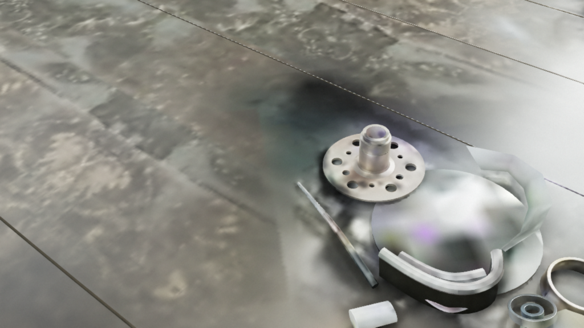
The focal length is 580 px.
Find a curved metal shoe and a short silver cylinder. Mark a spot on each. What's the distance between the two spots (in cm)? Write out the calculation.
Curved metal shoe: pixel (472, 295), depth ≈ 44.7 cm
Short silver cylinder: pixel (374, 318), depth ≈ 44.0 cm
Offset across the image ≈ 7.7 cm
Depth offset = 44.7 - 44.0 = 0.7 cm
Straight-line distance = √(offset across the image² + depth offset²) = √(7.7² + 0.7²) = 7.7 cm
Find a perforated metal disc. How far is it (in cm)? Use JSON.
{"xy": [362, 169], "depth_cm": 57.3}
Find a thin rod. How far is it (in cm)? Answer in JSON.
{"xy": [364, 270], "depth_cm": 48.7}
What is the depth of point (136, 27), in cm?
79.1
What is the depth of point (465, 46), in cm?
74.9
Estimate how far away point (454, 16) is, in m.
0.806
